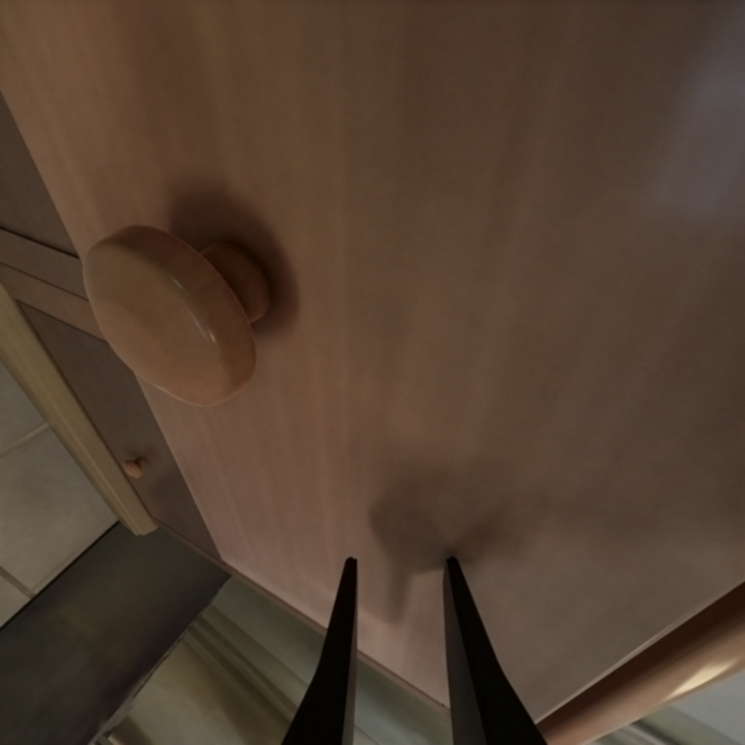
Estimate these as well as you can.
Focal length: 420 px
> What left/right and up/down correction puts pixel <53, 7> dead ahead of the jaws?
That's 2.5 in left and 4.9 in up.
> In the wrist camera, up or down from the end effector centerline, how far is pixel <254, 204>?
3.7 in up in the wrist view.
> Lining up with pixel <673, 632> — what's the left/right and up/down move for the gripper?
You'd go 6.3 in right and 5.4 in down.
> What's the approach-axis offset to pixel <254, 204> from the fingertips?
About 0.3 in, forward only.
> Is the target, pixel <254, 204>, left or right of where the fingers are?
Left, judging by the image.
> Pixel <53, 7> — how far ahead of the fingertips along the approach axis?
0.8 in or so.
> gripper pushed 0.9 in where it points... still short of pixel <673, 632>?
yes
